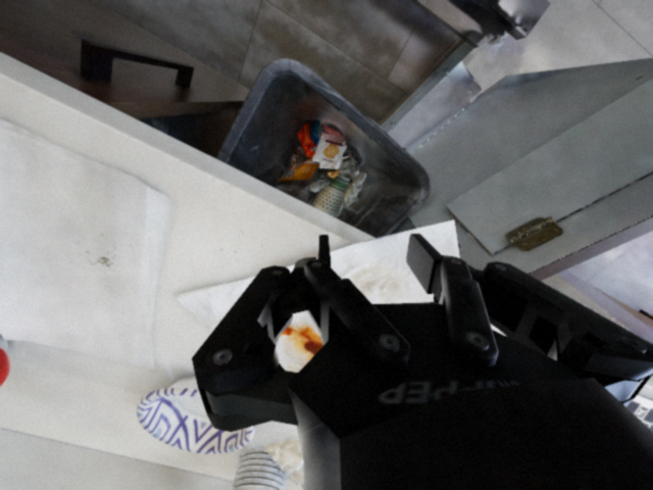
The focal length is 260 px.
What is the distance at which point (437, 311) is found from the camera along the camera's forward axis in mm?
96

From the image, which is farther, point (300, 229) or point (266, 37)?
point (266, 37)

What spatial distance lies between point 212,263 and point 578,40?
50.91 inches

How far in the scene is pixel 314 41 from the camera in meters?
0.850

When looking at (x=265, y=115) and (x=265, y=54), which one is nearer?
(x=265, y=115)

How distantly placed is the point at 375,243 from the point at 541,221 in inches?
10.02

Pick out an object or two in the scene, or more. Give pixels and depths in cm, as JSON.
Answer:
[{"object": "orange snack bag", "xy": [308, 170], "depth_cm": 65.0}, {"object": "sachet", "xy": [325, 147], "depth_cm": 64.6}]

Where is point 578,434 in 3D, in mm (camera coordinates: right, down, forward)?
(35, 26, 35)

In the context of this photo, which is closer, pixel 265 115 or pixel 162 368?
pixel 162 368

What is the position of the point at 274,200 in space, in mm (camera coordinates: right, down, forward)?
(-46, -40, 230)

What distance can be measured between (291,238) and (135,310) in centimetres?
20.0

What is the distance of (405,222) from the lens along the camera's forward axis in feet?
1.834

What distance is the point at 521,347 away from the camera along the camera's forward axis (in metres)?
0.082

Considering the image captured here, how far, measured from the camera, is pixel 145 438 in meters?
0.435

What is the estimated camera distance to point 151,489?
0.455 m

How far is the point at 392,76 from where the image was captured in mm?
892

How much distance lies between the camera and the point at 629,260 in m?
1.233

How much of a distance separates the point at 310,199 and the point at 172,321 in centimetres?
51.6
